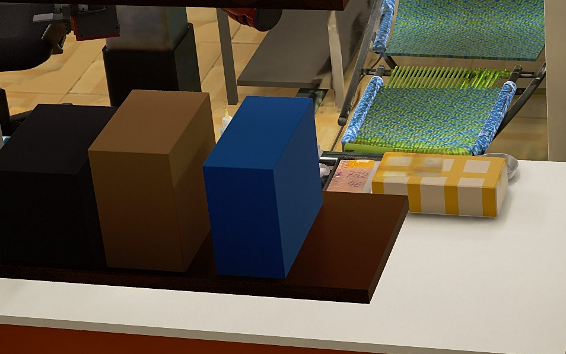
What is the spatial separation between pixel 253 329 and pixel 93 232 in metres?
1.042

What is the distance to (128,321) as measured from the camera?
308.5cm

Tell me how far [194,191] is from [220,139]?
76 mm

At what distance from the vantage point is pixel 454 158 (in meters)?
3.339

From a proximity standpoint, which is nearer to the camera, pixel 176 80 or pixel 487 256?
pixel 487 256

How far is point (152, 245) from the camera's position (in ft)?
6.495

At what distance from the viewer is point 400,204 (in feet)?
6.785

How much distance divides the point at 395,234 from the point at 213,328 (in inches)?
41.48

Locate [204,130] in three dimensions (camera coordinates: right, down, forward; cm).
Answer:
(-8.7, -5.1, 202.4)

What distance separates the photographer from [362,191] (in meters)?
3.363

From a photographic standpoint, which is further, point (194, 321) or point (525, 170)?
point (525, 170)

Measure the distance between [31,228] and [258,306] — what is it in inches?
43.72

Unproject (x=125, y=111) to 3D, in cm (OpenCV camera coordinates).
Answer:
(-17.4, -7.2, 201.3)

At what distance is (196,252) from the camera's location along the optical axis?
2017 mm

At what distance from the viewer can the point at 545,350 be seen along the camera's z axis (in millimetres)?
2892

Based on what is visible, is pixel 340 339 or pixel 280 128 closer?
pixel 280 128

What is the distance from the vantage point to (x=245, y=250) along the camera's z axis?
1949mm
